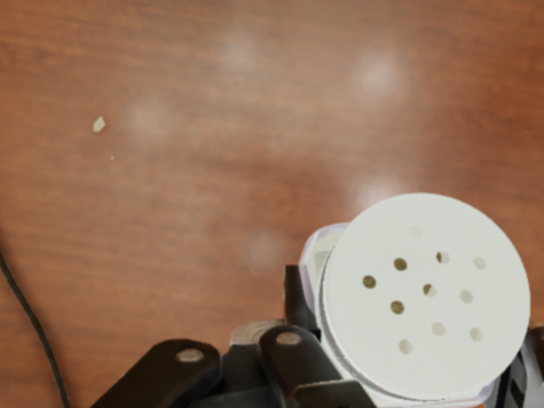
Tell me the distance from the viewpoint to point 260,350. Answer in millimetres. Approximately 121 millimetres.
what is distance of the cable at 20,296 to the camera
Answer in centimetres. About 33.7 centimetres from the camera.
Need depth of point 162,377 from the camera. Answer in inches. The depth is 4.3 inches.
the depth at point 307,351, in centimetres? Maybe 11.9 centimetres.
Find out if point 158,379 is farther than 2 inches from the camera Yes.
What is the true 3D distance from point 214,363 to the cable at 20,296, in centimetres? I get 25.3 centimetres.
